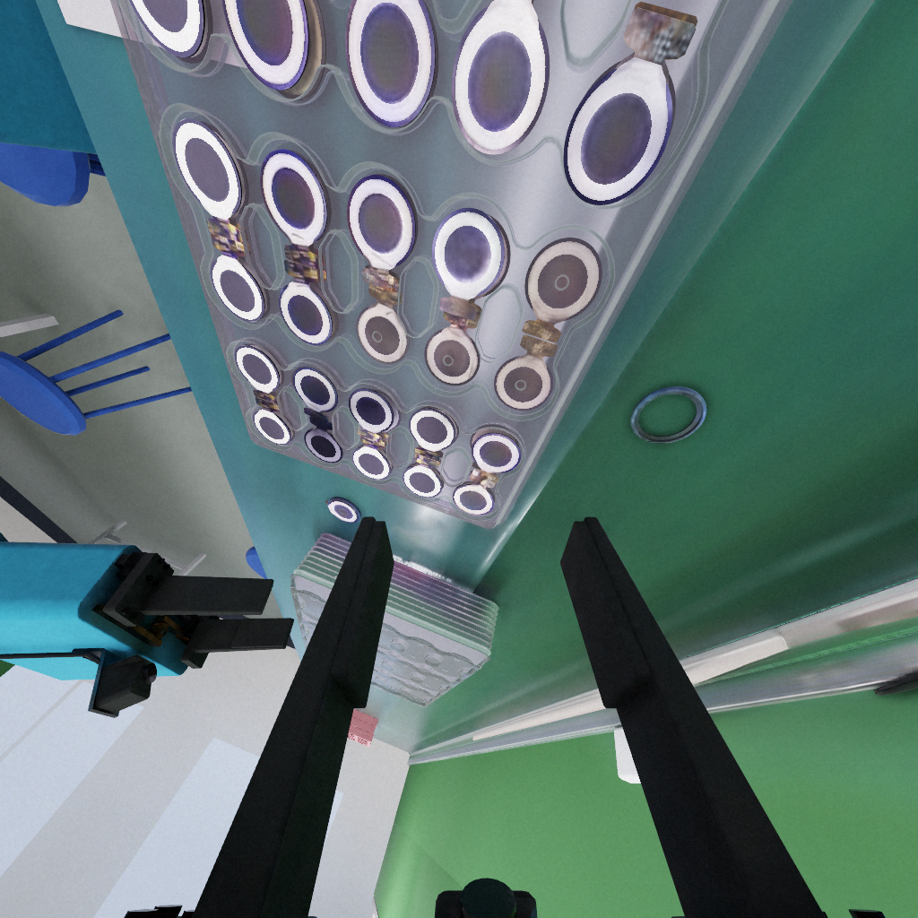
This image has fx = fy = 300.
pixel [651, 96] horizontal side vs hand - Right.
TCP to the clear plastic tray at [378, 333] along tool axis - 173 mm.
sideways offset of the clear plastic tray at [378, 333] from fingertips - Left by 66 mm.
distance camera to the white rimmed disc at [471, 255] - 176 mm.
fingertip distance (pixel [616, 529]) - 285 mm.
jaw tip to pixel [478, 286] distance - 159 mm.
